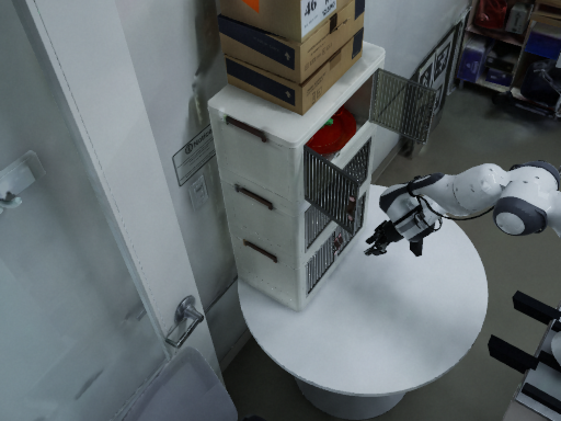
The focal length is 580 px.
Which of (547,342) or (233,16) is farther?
(547,342)

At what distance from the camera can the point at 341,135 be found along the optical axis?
1823 mm

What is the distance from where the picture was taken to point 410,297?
6.784 feet

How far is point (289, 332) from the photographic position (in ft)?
6.562

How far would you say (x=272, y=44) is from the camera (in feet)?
4.536

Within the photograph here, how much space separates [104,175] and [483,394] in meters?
2.052

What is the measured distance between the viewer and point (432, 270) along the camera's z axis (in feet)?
7.016

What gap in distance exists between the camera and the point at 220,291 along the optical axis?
7.454 ft

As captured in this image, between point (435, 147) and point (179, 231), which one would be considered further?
point (435, 147)

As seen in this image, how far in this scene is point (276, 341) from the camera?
6.499 ft

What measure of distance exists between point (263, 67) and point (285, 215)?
431mm

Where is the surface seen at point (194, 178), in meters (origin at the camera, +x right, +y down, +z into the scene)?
(-0.266, -0.100, 1.779)

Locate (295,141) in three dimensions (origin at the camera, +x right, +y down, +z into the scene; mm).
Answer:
(37, -170, 1425)

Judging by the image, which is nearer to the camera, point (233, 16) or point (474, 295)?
point (233, 16)

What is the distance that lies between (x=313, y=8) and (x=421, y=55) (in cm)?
195.8

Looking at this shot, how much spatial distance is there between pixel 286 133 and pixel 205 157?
0.418 meters

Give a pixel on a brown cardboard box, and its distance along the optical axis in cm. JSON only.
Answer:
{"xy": [343, 27], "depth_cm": 147.1}

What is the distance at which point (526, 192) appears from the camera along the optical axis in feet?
4.433
